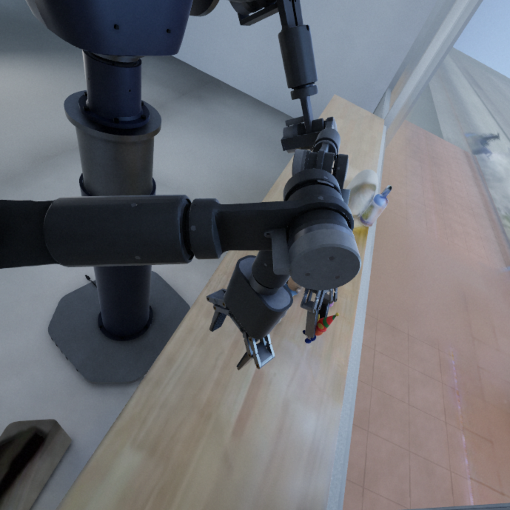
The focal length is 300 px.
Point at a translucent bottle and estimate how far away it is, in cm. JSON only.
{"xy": [368, 219], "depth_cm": 112.3}
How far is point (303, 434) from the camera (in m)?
0.59
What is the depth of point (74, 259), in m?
0.24
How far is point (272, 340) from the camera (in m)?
0.70
